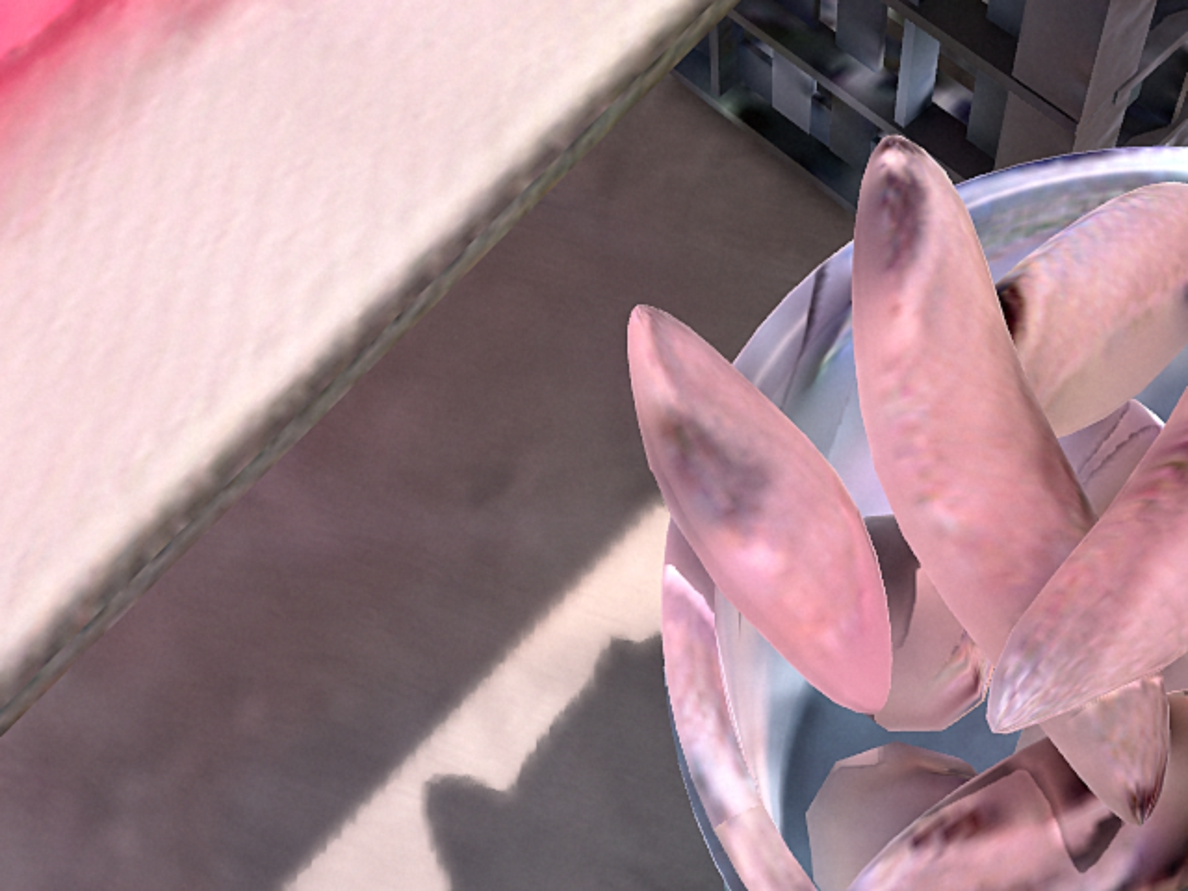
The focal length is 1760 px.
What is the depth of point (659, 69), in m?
0.296
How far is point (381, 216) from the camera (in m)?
0.290
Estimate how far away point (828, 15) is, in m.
0.648
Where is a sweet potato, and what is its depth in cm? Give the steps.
Location: (743, 511)
Endpoints: (631, 311), (887, 695)
Span in the image = sqrt((887 - 631)**2 + (695 - 311)**2) = 462 px
Real span ~ 9.0 cm
Distance = focal length * real span / span in the image = 1760 * 9.0 / 462 = 34.3 cm
